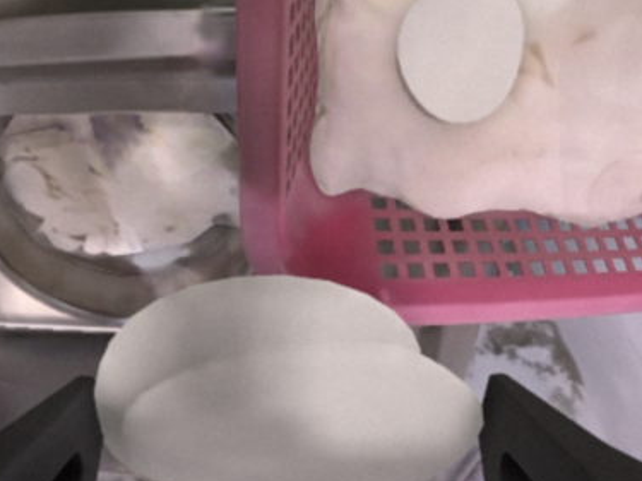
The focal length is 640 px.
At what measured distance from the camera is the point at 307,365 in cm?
10.3

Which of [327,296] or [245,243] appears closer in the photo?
[327,296]

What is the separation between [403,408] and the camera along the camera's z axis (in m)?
0.11

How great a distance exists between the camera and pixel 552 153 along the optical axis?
28.4cm

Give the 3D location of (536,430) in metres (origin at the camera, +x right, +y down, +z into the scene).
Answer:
(0.032, 0.029, 0.089)

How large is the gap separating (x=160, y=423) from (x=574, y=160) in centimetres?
23.9

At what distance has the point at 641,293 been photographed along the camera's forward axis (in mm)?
263

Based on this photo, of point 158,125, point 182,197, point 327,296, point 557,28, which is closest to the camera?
point 327,296

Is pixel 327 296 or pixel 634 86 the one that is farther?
pixel 634 86

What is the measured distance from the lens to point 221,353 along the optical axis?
10.3cm

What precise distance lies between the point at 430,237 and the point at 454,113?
5.4cm

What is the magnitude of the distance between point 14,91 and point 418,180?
265mm

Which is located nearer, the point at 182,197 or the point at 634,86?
the point at 634,86

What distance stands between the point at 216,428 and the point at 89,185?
569mm

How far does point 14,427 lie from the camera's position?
0.09 metres

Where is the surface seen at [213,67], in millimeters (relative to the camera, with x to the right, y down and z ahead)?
(-64, -103, 366)

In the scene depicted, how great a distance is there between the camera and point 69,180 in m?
0.62

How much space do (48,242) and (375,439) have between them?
647 mm

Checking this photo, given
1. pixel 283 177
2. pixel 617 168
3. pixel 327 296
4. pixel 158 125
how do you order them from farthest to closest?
pixel 158 125 > pixel 617 168 > pixel 283 177 > pixel 327 296

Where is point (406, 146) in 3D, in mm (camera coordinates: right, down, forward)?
(39, -42, 282)

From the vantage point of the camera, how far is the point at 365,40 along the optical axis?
0.812 feet

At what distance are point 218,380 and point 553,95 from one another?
0.23 m

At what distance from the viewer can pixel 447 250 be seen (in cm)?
27.0
